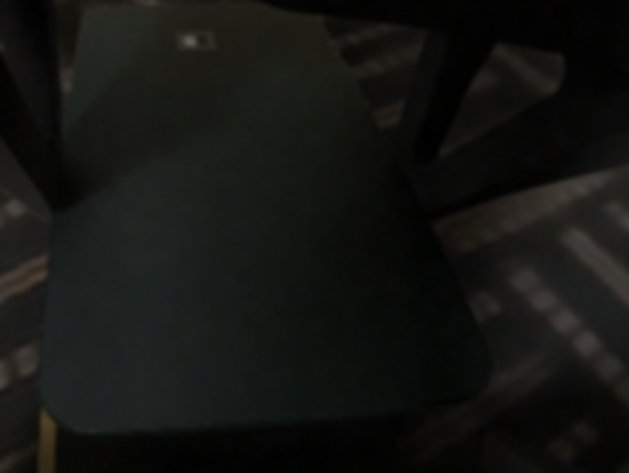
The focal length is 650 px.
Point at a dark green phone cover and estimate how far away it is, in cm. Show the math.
Pixel: (219, 131)
Opposite edges: (52, 225), (419, 202)
Apparent size = sqrt((419 - 52)^2 + (225 - 202)^2) = 368 px
Physical size ≈ 7.0 cm
Distance = focal length * physical size / apparent size = 650 * 7.0 / 368 = 12.4 cm
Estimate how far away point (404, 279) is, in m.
0.109
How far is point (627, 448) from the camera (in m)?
0.120
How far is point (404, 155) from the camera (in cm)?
13.0
